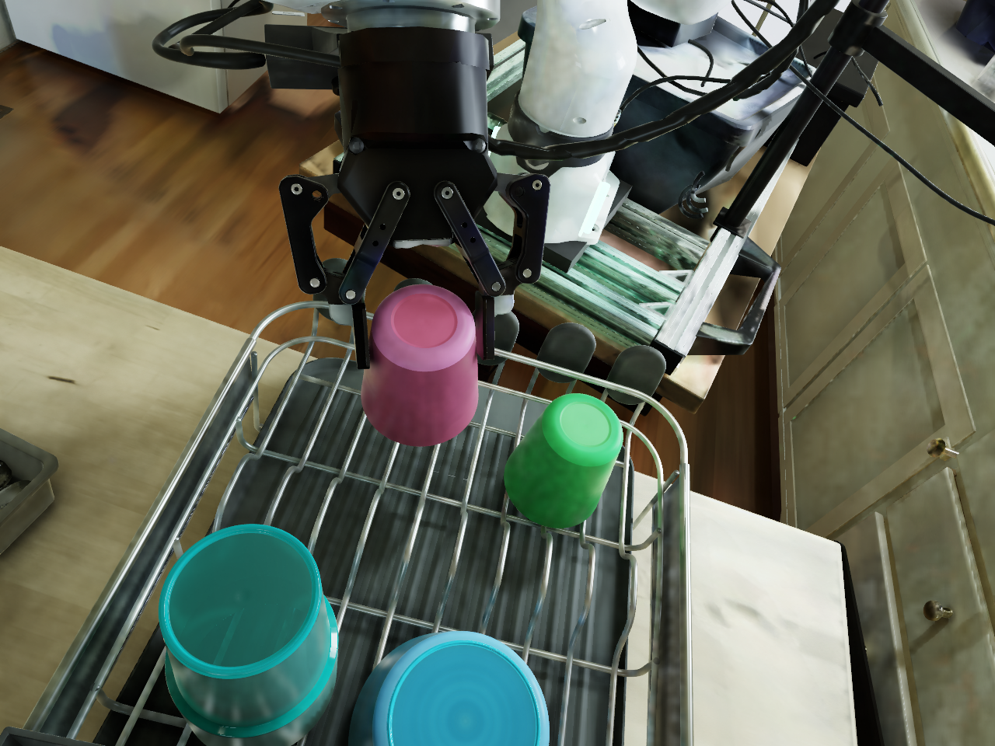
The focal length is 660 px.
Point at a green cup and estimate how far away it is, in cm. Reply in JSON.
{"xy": [541, 465], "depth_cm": 45.2}
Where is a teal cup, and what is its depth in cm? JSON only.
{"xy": [232, 594], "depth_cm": 28.3}
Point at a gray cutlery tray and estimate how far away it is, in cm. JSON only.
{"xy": [34, 468], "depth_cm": 45.6}
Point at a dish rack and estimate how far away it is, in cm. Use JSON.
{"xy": [671, 686], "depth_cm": 39.9}
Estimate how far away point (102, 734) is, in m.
0.36
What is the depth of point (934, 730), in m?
0.90
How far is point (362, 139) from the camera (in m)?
0.33
